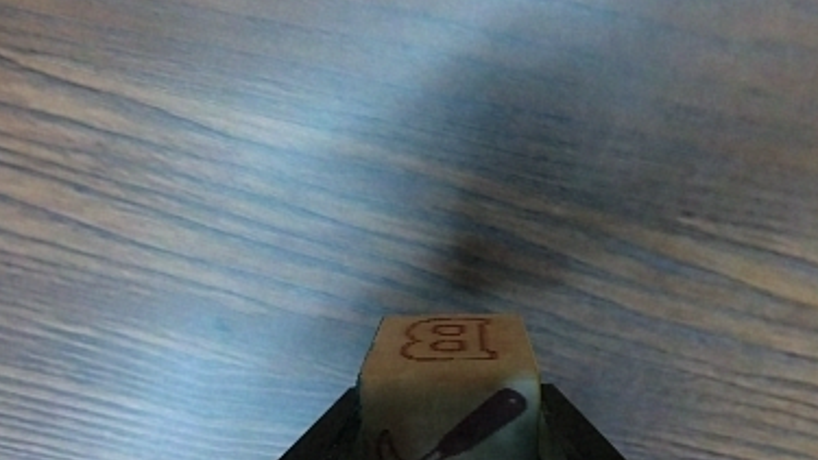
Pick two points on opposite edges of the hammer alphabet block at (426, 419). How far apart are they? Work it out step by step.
Actual size ≈ 2.9 cm
Endpoints: (359, 419), (538, 419)
Apparent size = 538 − 359 = 179 px
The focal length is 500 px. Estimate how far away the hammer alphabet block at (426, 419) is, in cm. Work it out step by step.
Depth = focal length × actual size ÷ apparent size = 500 × 2.9 ÷ 179 = 8.1 cm
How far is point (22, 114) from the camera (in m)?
0.125
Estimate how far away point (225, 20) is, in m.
0.121
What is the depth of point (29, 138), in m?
0.127
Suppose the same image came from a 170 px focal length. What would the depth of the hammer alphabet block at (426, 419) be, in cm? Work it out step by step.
Depth = focal length × actual size ÷ apparent size = 170 × 2.9 ÷ 179 = 2.8 cm
